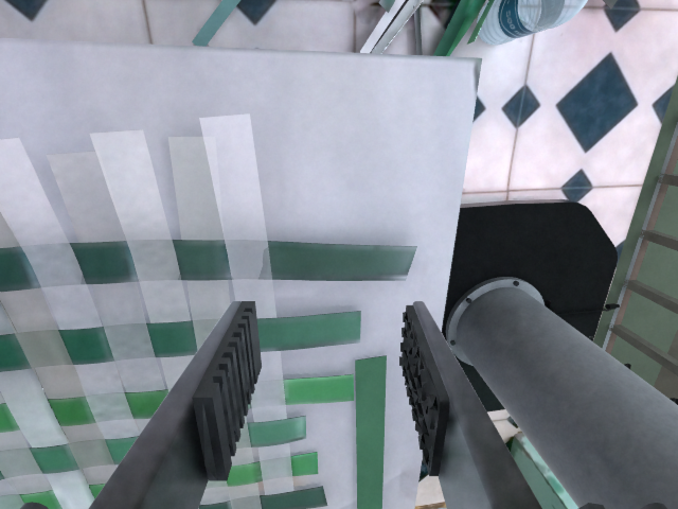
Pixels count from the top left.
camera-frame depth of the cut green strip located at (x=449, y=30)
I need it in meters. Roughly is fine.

About 0.54 meters.

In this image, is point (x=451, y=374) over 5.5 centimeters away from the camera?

Yes.

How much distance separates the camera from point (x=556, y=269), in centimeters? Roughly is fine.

About 71 centimeters.

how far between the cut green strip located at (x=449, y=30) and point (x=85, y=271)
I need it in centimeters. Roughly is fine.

About 60 centimeters.

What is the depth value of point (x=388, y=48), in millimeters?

About 561 millimeters.

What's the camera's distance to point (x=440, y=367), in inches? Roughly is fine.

About 3 inches.

